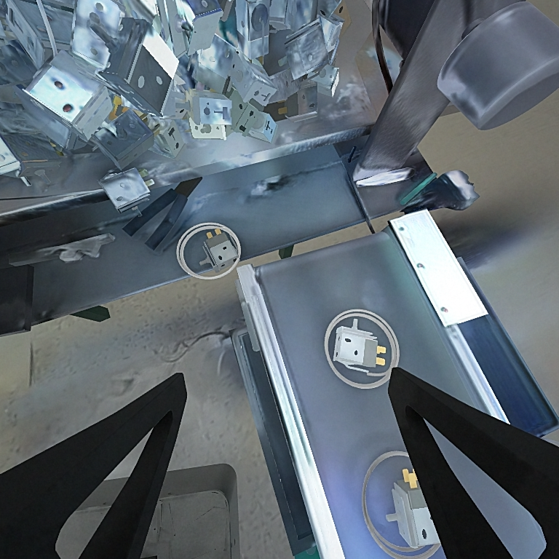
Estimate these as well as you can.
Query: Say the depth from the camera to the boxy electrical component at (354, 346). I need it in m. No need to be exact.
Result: Depth: 0.28 m.
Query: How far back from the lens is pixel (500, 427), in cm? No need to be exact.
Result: Pixel (500, 427) sits about 6 cm away.
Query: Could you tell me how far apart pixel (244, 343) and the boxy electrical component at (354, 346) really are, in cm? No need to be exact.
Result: Best guess: 32 cm.
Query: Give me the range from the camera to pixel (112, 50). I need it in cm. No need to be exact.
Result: That's 15 cm.
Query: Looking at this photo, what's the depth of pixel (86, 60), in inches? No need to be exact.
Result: Around 6 in.
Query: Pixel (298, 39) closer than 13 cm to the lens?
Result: no
